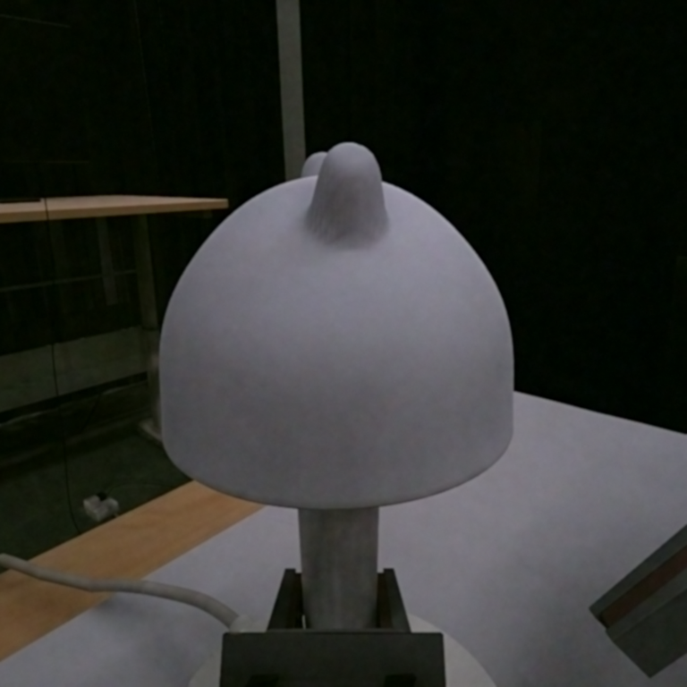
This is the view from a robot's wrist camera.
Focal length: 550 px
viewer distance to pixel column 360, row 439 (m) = 0.10
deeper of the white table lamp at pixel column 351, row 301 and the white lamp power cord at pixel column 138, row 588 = white lamp power cord
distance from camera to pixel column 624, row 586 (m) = 0.16
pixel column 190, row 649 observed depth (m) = 0.27
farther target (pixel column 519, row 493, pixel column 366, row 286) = pixel column 519, row 493
